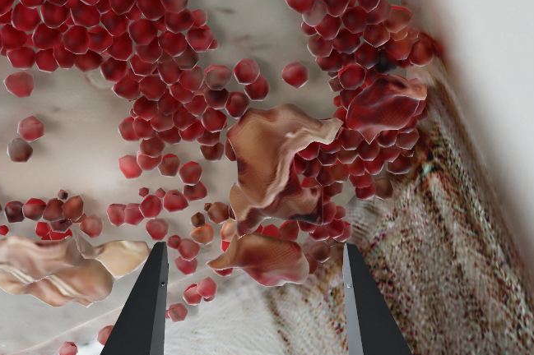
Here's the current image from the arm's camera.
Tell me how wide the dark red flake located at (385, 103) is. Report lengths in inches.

0.4

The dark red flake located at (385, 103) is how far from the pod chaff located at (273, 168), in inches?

1.0

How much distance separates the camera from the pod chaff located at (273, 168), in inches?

5.6

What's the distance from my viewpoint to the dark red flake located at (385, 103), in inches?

5.4

